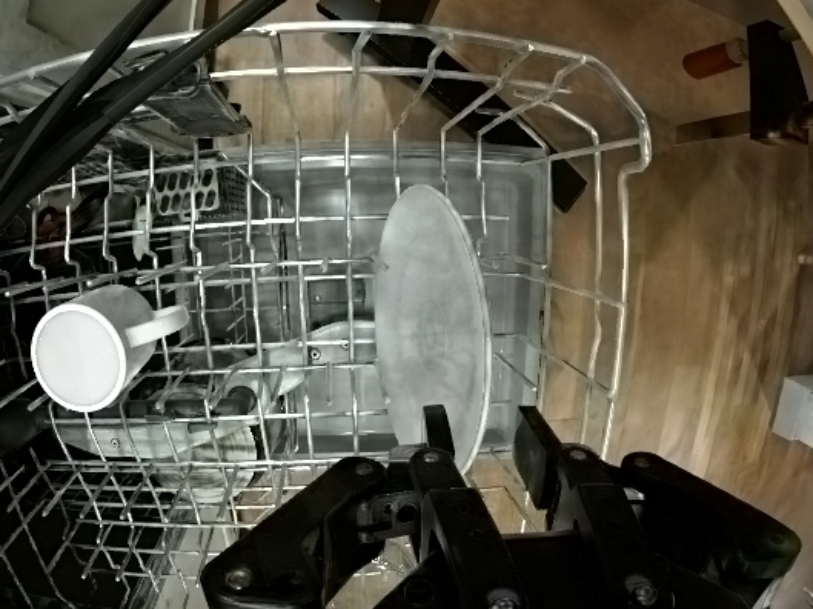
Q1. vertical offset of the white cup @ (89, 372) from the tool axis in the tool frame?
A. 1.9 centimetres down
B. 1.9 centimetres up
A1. A. 1.9 centimetres down

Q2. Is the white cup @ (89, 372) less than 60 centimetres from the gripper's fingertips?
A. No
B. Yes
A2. B. Yes

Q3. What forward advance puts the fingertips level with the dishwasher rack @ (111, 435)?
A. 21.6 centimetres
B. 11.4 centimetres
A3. A. 21.6 centimetres

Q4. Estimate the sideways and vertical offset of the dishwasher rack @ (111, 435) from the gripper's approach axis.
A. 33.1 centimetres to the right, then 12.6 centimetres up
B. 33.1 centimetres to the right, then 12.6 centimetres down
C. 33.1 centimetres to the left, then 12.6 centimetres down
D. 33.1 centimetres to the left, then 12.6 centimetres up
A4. C. 33.1 centimetres to the left, then 12.6 centimetres down

